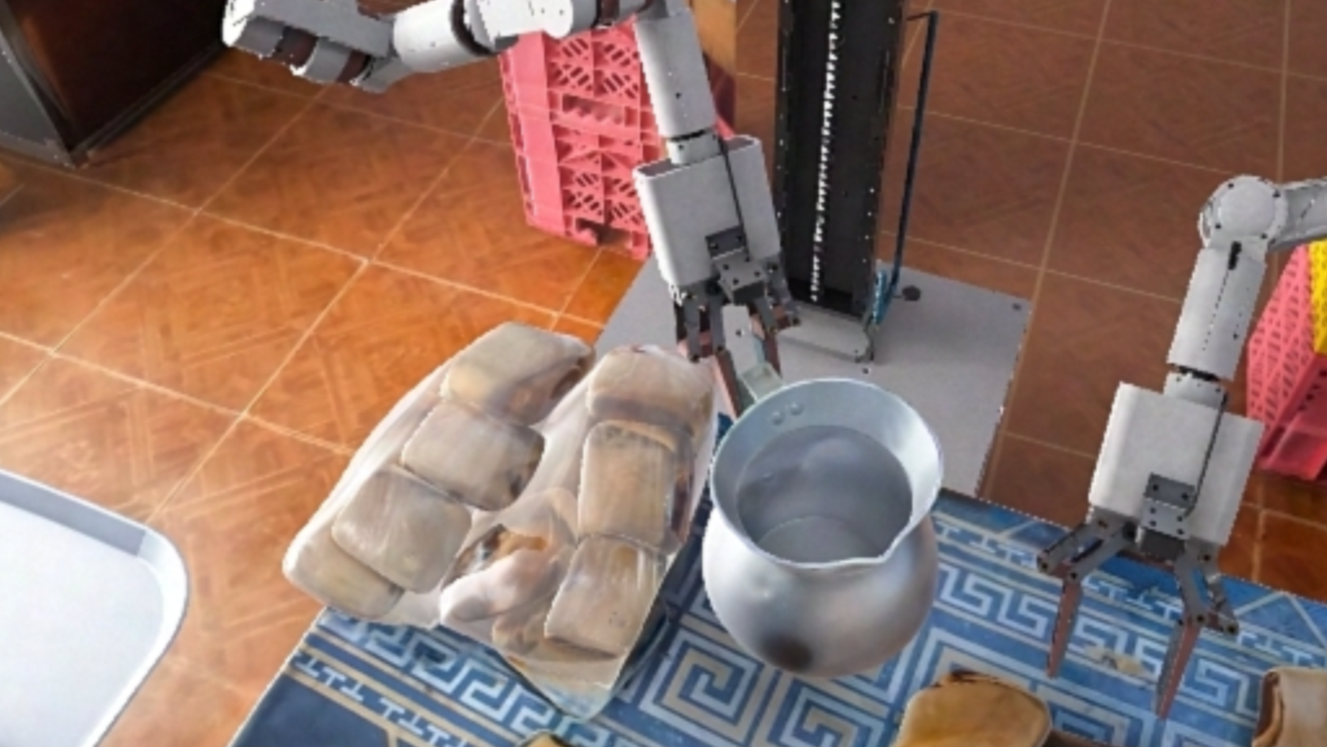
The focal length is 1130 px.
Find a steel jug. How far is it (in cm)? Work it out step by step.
Pixel: (820, 603)
Opposite edges: (809, 676), (838, 379)
Apparent size = sqrt((838 - 809)**2 + (676 - 379)**2) = 298 px
Physical size ~ 20.4 cm
Distance from the camera = focal length * physical size / apparent size = 1130 * 20.4 / 298 = 77.4 cm
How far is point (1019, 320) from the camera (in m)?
1.62
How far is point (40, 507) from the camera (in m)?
0.95
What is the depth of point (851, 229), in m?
1.50
